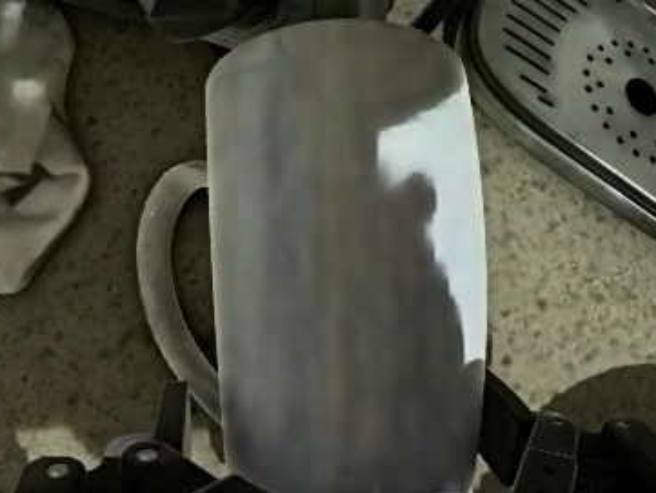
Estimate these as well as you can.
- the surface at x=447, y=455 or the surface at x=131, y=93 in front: the surface at x=447, y=455
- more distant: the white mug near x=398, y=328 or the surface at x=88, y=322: the surface at x=88, y=322
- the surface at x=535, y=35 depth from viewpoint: 20 cm
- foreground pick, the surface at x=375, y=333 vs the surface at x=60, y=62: the surface at x=375, y=333
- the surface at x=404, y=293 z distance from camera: 12 cm
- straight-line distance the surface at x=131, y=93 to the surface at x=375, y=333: 16 cm
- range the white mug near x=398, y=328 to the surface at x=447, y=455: 4 cm
